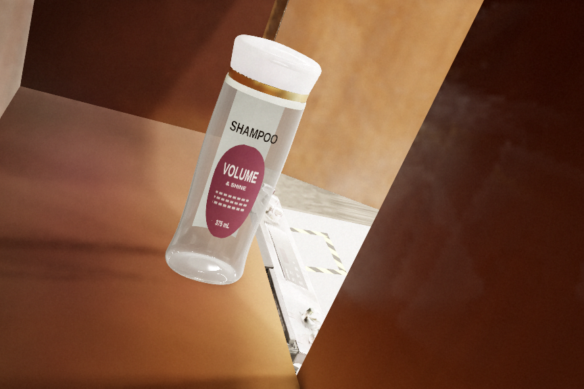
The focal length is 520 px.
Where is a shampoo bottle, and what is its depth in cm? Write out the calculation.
Pixel: (224, 189)
Edge pixels: (196, 167), (272, 194)
Apparent size = √((272 − 196)² + (194 − 167)²) = 81 px
Physical size ≈ 6.6 cm
Depth = focal length × physical size / apparent size = 520 × 6.6 / 81 = 42.4 cm
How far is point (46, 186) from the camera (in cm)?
49.8
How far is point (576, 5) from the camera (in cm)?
23.6
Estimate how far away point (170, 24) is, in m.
0.675
